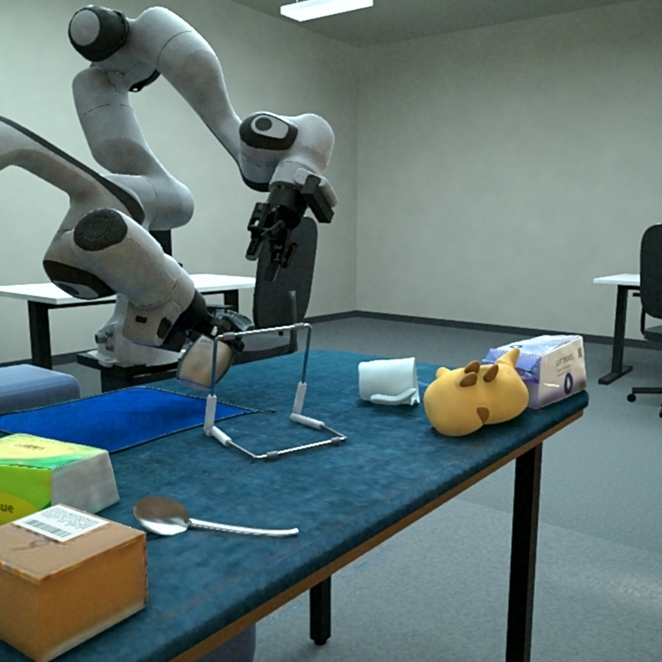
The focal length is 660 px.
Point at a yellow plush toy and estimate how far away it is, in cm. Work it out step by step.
Position in the image: (475, 384)
Edge pixels: (468, 364), (484, 424)
Size in pixels = sqrt((484 - 468)**2 + (424 - 364)**2) = 62 px
Physical size ~ 9.1 cm
Depth = focal length * physical size / size in pixels = 660 * 9.1 / 62 = 96.9 cm
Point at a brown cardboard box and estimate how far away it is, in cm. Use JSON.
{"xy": [61, 572], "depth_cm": 47.0}
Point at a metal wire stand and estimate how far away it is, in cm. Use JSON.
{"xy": [212, 404], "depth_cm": 95.0}
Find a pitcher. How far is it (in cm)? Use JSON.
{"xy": [375, 386], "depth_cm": 114.5}
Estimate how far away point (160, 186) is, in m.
1.376
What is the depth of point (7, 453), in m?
0.686
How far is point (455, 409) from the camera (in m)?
0.965
